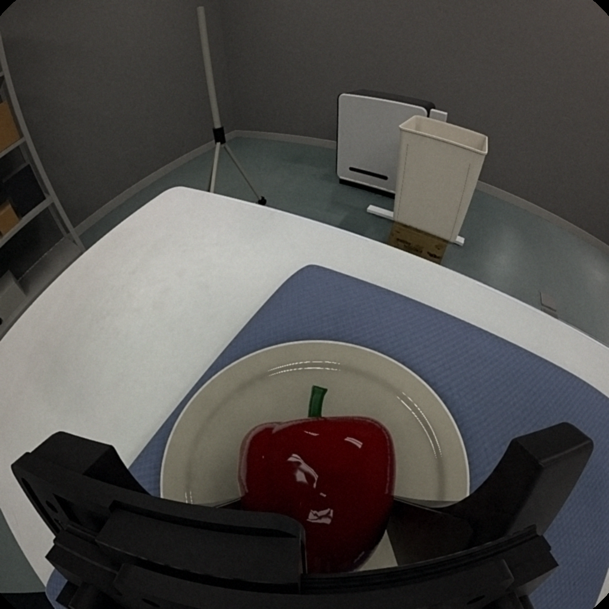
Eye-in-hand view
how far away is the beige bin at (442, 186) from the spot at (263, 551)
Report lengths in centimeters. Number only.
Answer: 120.4
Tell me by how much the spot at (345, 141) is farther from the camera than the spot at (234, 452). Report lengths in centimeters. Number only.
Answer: 151.2
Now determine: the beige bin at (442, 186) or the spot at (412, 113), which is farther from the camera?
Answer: spot at (412, 113)
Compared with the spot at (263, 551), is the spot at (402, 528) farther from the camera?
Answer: Yes
